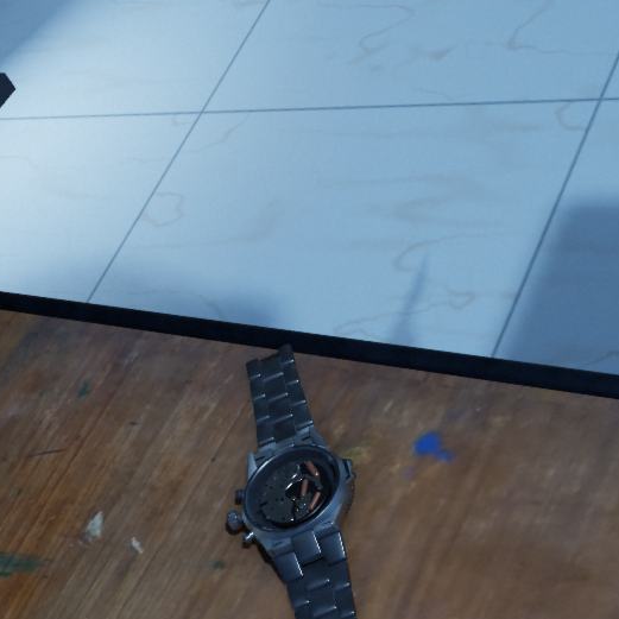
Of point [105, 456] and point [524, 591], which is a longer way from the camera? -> point [105, 456]
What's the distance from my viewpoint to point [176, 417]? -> 65.6 centimetres
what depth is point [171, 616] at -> 58.5 centimetres
